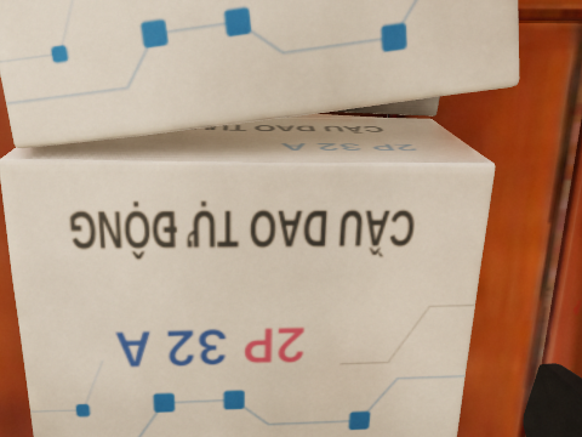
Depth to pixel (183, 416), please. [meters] Seen from the camera, pixel (183, 416) lies at a depth of 0.11m.
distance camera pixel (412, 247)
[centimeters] Measured from the camera, pixel (412, 247) is 10cm away.
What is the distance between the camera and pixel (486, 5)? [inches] From where the picture was taken, pixel (486, 5) is about 4in away.
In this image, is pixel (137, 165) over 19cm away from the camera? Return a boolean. false
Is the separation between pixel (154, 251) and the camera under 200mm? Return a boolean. true
